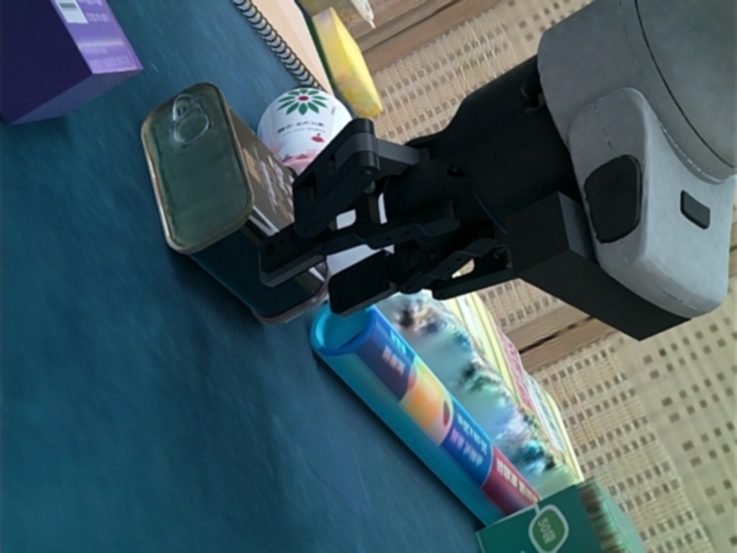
**Question:** Guess how far point [57, 100] is from the lens. Answer in cm. A rough figure will do. Tell me briefly.
**Answer:** About 52 centimeters from the camera.

**Question:** Find the distance between point [57, 100] and point [425, 142]. Answer in cm. A rough figure will do. Tell me briefly.
**Answer:** Around 15 centimeters, point to point.

**Question:** Quick one: depth of point [425, 142], in cm? A rough figure will do. Answer in a sentence.
**Answer:** Point [425, 142] sits about 53 centimeters away.

**Question:** the depth at point [60, 262], in cm? A rough figure will do. Answer in a sentence.
**Answer:** It's about 50 centimeters away.

**Question:** distance from camera to point [478, 483], in cm? A rough figure will do. Tell me briefly.
**Answer:** Maybe 88 centimeters.

**Question:** For this image, determine the depth of point [687, 543]. Answer in cm. A rough figure will do. Tell me briefly.
**Answer:** About 135 centimeters.

**Question:** Of the two, point [339, 474] and point [581, 350], which is closest to the camera? Answer in a sentence.
**Answer:** Point [339, 474] is closer.

